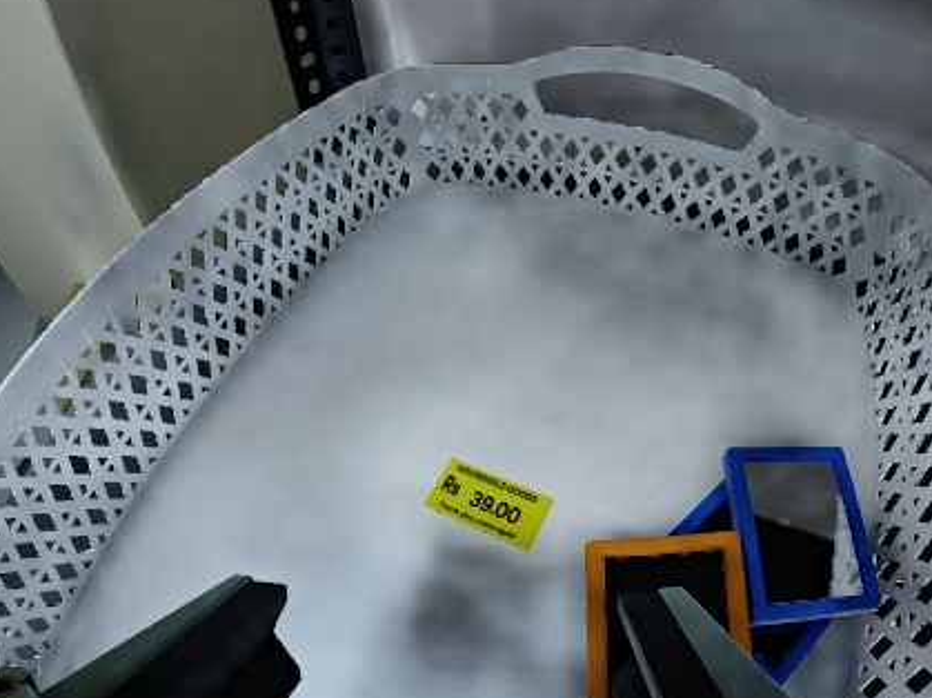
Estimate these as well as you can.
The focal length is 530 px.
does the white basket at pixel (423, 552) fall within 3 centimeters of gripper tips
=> no
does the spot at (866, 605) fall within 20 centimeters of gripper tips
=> yes
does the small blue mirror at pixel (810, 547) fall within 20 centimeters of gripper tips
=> yes
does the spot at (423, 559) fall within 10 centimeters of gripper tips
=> yes
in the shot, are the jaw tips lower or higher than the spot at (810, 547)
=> lower
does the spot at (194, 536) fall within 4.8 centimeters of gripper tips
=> no
